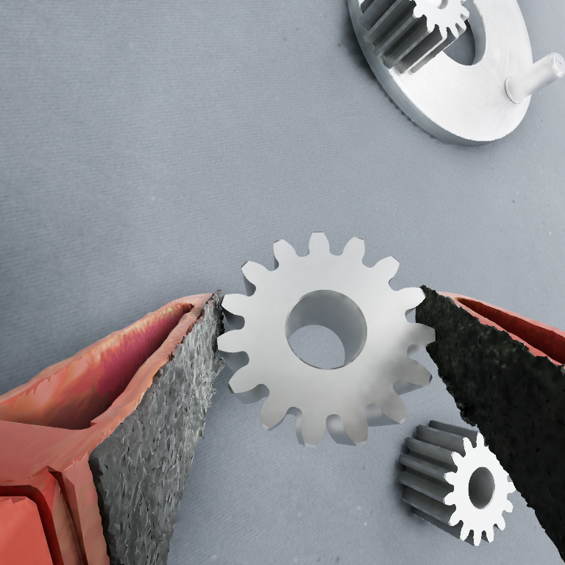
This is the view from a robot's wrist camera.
Input: How far away along the pointing direction is the planetary gear at 421,39 from the gripper fingertips? Report lengths in centimetres. Reply in plain English.
Output: I'd say 10.8 centimeters.
Input: Lining up with the planetary gear at 421,39 — what's the left/right and up/down move for the gripper? Report lengths in centimetres. Reply in plain English.
Output: Go 5.1 centimeters to the right and 8.5 centimeters up.
